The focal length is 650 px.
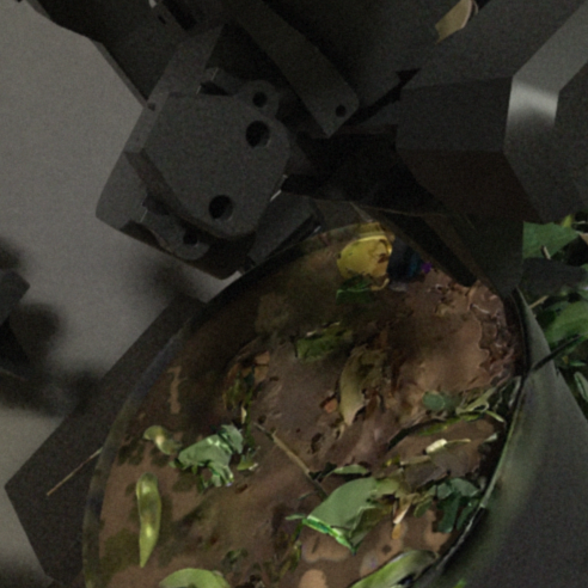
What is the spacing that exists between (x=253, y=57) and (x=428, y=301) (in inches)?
8.26

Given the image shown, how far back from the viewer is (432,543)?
0.251 meters

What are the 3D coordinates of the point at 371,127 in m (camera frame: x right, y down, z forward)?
(0.021, -0.045, 0.177)

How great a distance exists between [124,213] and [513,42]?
96 mm

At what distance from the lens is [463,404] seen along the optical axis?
11.18 inches

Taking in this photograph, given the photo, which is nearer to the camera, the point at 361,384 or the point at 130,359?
the point at 361,384

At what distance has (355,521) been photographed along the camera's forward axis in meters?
0.266

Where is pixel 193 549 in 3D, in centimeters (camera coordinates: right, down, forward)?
(-4.9, 12.5, 31.9)

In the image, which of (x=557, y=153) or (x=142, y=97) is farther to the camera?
(x=142, y=97)

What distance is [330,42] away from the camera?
0.165 metres

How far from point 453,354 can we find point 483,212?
0.590 feet

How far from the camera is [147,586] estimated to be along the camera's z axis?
1.047ft

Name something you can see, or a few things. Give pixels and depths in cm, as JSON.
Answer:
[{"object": "green leaf", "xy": [351, 495], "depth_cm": 27.3}, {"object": "dry curled leaf", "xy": [356, 373], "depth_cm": 32.8}, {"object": "yellow leaf", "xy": [371, 256], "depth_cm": 39.0}, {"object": "green leaves", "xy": [224, 448], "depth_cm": 34.3}]

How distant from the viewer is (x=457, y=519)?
9.90 inches

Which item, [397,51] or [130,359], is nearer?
[397,51]

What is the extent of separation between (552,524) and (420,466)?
0.062m

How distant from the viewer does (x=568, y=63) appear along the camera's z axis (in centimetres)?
11.4

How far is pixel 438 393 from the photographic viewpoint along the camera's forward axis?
0.296 m
